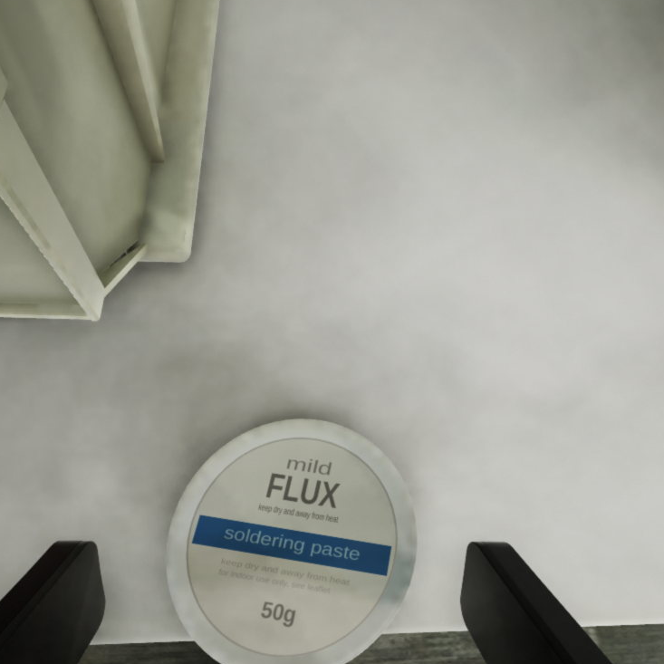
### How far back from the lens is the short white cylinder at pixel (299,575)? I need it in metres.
0.077

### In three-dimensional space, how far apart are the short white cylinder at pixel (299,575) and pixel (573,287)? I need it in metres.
0.137

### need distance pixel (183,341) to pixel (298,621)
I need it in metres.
0.091

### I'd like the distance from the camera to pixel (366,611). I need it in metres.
0.076

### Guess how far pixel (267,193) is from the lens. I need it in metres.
0.153

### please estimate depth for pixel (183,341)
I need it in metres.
0.126

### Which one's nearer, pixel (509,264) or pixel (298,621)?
pixel (298,621)

